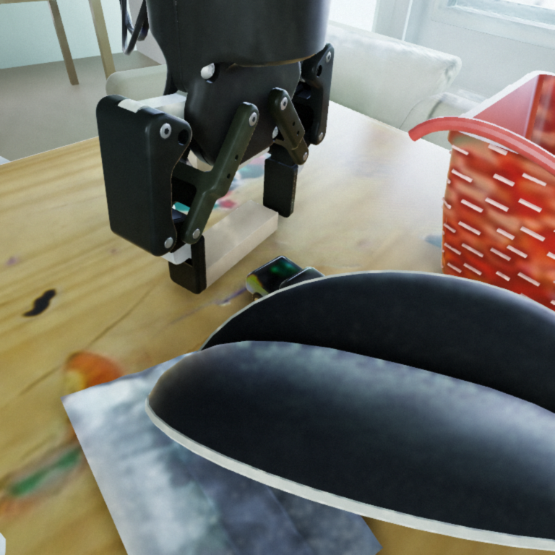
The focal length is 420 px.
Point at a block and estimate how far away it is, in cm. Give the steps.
Location: (221, 239)
Edges: (218, 221), (246, 254)
Size in the image = √((246 − 218)² + (254 − 221)²) = 43 px
True size ≈ 2.7 cm
Distance = focal length × true size ÷ size in the image = 420 × 2.7 ÷ 43 = 26.4 cm
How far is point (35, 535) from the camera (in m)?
0.146
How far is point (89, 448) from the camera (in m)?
0.147
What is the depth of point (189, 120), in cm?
16.6
